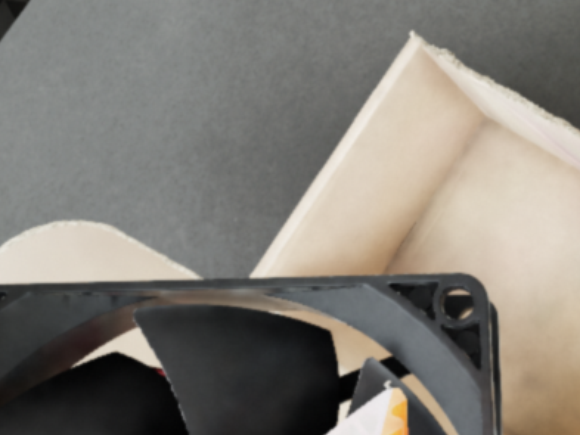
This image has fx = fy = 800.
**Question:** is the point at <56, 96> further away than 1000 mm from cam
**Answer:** no

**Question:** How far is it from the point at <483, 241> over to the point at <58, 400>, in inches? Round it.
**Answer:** 10 in

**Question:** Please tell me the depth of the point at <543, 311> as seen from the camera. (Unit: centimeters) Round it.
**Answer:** 35 cm

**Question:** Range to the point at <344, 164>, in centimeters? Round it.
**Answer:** 33 cm

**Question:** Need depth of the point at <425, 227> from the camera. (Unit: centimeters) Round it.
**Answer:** 39 cm

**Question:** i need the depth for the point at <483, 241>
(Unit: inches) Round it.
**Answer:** 15 in

